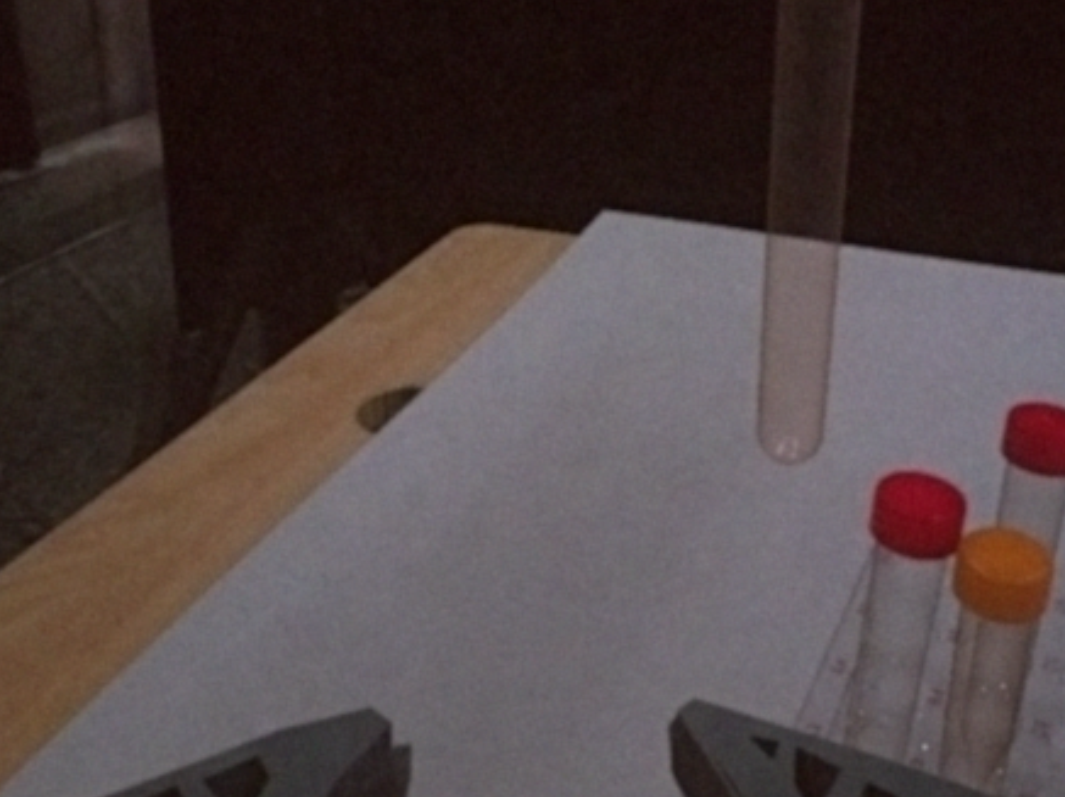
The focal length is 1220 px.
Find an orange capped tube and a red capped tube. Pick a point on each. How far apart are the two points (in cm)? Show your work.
Orange capped tube: pixel (793, 315), depth ≈ 24.9 cm
Red capped tube: pixel (888, 639), depth ≈ 28.1 cm
Gap in the image plane ≈ 8.1 cm
Depth gap = 28.1 - 24.9 = 3.2 cm
Distance = sqrt(gap in the image plane^2 + depth gap^2) = sqrt(8.1^2 + 3.2^2) = 8.7 cm
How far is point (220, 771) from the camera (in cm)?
9.7
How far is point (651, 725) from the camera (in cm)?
37.6
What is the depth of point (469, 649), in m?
0.404
